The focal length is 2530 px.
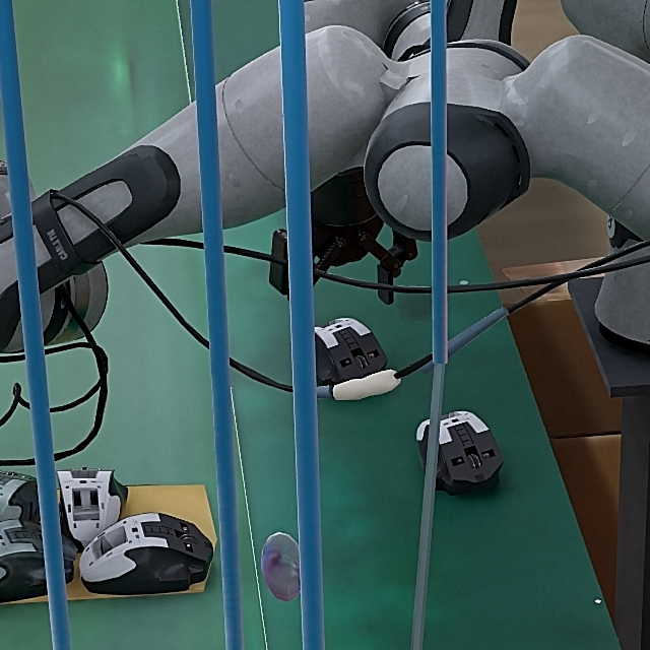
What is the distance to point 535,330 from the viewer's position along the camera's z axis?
344.1 cm

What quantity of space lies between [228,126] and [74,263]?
6.28 inches

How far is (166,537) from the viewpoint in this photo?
2.204m

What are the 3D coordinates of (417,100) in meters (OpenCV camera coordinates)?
(0.068, -0.165, 1.863)

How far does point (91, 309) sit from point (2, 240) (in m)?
0.138

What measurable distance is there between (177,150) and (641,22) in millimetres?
634

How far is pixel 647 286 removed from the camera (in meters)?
2.508

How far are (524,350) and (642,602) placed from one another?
0.809 metres

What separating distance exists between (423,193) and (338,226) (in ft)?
2.072

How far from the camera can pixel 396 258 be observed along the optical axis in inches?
98.72

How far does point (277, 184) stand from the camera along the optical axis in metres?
1.934

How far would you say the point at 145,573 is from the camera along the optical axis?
2189 mm

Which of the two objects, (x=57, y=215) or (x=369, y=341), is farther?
(x=369, y=341)

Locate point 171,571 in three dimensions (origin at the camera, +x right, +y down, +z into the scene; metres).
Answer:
(-0.133, 0.213, 2.195)

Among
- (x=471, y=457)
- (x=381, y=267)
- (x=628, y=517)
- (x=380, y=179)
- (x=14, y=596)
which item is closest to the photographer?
(x=380, y=179)

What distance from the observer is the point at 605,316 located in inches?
100.72

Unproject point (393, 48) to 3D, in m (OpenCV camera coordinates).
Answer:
(0.064, -0.258, 2.360)

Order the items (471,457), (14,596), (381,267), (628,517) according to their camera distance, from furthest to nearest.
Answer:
(628,517), (381,267), (471,457), (14,596)

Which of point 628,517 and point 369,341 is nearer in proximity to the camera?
point 369,341

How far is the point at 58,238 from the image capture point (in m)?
1.948

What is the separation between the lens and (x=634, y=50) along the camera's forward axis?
2423mm

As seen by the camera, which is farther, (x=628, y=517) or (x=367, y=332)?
(x=628, y=517)

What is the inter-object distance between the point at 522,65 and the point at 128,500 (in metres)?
0.622
